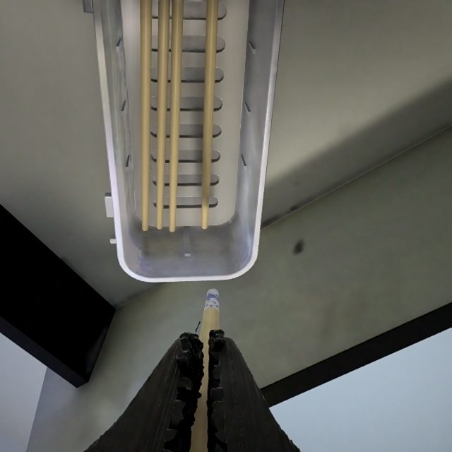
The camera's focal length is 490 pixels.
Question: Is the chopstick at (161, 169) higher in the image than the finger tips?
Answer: yes

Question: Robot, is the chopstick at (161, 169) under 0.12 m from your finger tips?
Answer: no

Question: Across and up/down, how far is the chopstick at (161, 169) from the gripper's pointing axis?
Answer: 0.043 m left, then 0.063 m down

